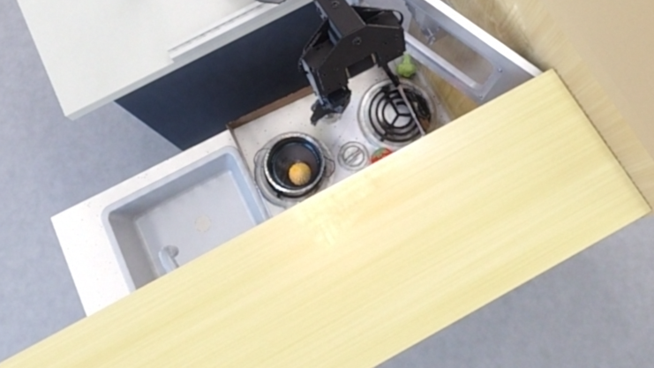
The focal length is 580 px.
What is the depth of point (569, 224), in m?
0.546
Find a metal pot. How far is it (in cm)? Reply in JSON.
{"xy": [278, 167], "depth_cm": 98.3}
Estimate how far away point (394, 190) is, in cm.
56.6
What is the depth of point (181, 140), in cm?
142.6
